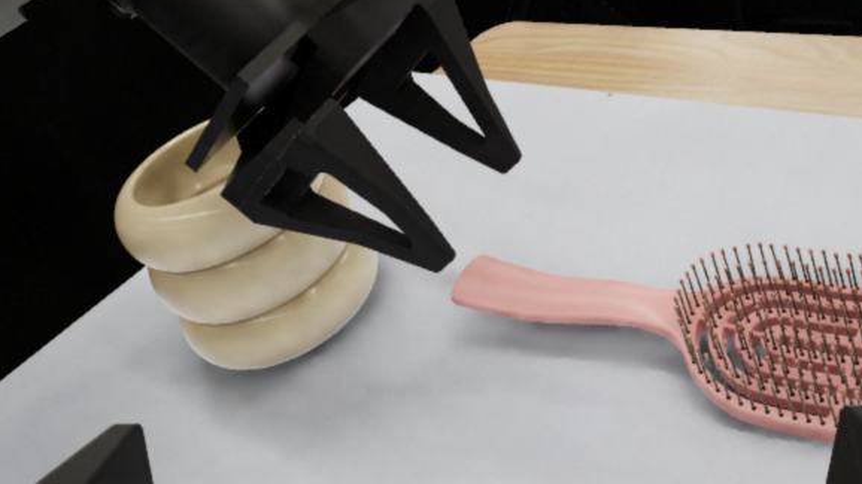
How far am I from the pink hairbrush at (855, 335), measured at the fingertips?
about 30.5 centimetres
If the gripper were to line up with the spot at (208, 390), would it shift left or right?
left
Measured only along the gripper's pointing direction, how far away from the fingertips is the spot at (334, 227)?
about 25.3 centimetres
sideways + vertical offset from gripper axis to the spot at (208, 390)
12.5 centimetres left and 25.8 centimetres down
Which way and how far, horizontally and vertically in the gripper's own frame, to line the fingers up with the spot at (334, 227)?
5.1 centimetres left and 13.0 centimetres down
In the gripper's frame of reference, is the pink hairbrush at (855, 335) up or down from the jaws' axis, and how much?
15.7 centimetres down
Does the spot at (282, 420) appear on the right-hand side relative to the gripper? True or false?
false
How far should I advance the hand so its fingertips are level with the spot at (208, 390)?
about 30.9 centimetres
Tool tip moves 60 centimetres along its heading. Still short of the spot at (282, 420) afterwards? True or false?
false
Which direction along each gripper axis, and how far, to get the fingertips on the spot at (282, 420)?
8.3 centimetres left, 24.4 centimetres down and 27.2 centimetres forward
